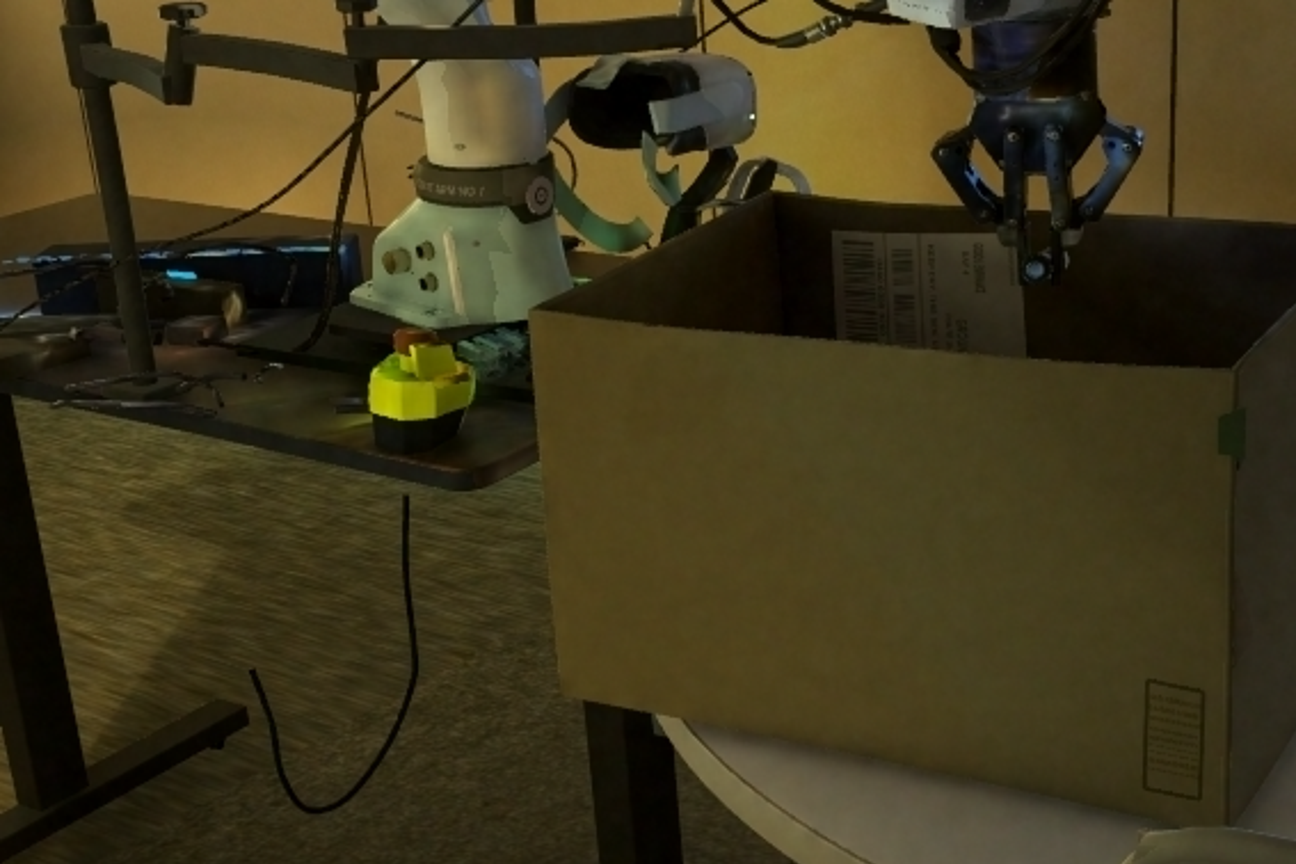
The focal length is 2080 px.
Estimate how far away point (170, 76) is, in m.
1.56
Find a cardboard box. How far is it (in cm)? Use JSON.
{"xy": [1194, 437], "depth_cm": 110.5}
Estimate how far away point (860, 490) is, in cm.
120.9
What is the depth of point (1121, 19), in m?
3.18
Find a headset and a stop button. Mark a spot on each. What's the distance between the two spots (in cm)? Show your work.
Headset: at (668, 94), depth ≈ 207.9 cm
Stop button: at (405, 421), depth ≈ 169.0 cm
Gap in the image plane ≈ 40.5 cm
Depth gap = 207.9 − 169.0 = 38.9 cm
Total distance = √(gap in the image plane² + depth gap²) = √(40.5² + 38.9²) = 56.2 cm
